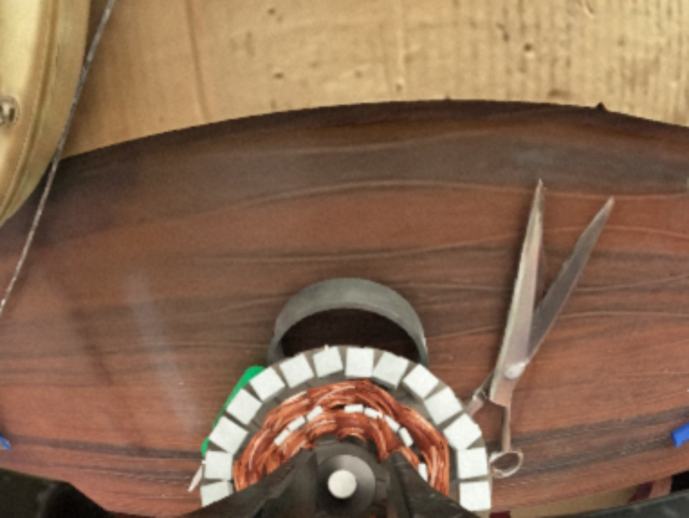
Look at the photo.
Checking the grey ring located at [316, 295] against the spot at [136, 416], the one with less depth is the grey ring located at [316, 295].
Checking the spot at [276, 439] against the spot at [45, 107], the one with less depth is the spot at [45, 107].
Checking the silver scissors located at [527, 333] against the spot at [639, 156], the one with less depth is the spot at [639, 156].
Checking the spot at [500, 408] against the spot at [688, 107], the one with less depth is the spot at [688, 107].
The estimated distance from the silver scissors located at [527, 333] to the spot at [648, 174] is 9.3 cm.
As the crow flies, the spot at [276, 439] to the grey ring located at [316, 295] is 5.9 cm.
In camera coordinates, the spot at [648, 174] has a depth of 15.0 cm.
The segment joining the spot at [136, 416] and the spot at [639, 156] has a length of 29.8 cm.
